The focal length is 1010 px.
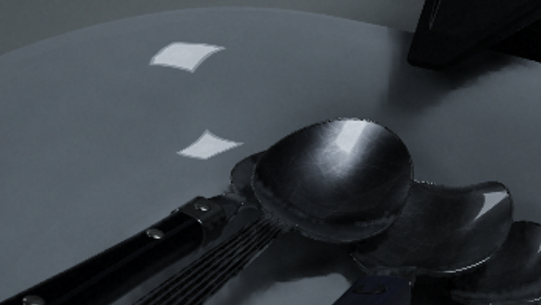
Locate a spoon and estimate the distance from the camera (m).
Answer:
[296,175], 0.283 m

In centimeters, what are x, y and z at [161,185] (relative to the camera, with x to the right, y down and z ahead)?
(-3.1, 0.9, 29.6)

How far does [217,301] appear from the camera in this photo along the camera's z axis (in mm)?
248

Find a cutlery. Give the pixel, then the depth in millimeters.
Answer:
[65, 291], 196 millimeters

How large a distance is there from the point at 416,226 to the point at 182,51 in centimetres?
9.5

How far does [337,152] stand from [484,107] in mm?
49

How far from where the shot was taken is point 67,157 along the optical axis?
11.10 inches

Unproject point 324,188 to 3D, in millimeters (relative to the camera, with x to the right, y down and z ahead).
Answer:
(15, 10, 285)

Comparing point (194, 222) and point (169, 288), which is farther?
point (194, 222)

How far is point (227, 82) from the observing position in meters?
0.320

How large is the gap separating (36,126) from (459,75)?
0.421ft

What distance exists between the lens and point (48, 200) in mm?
271

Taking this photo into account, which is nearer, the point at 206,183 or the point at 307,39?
the point at 206,183

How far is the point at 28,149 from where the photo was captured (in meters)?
0.273

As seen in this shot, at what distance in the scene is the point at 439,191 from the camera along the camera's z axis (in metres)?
0.289

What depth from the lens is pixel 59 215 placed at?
0.271 m

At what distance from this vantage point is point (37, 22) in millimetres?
426

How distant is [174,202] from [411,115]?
79 millimetres

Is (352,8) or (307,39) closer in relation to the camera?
(307,39)
